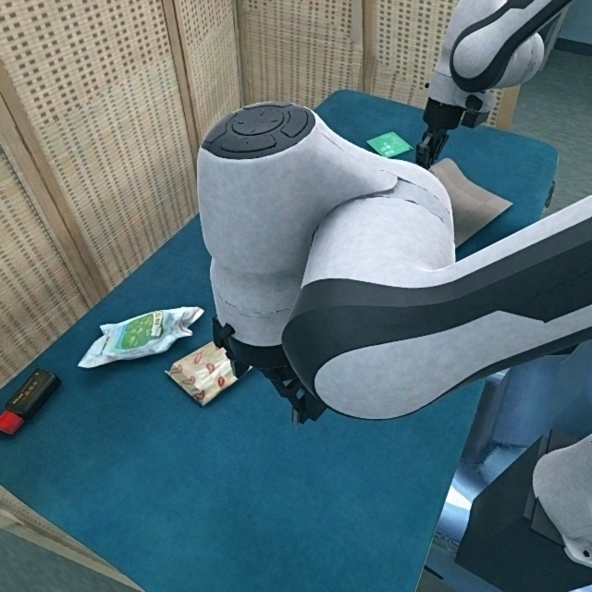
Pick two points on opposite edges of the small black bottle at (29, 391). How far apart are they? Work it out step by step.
Real size ≈ 4.9 cm
Opposite edges: (21, 384), (44, 404)
Size in the image = sqrt((44 - 21)^2 + (404 - 384)^2) = 30 px
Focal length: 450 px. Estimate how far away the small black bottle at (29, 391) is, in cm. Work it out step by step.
Depth = focal length * real size / size in the image = 450 * 4.9 / 30 = 73.5 cm
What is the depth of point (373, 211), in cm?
26.5
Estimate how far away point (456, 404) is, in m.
0.749
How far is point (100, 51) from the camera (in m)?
0.980
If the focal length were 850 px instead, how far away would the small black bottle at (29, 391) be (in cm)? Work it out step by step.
Depth = focal length * real size / size in the image = 850 * 4.9 / 30 = 138.8 cm
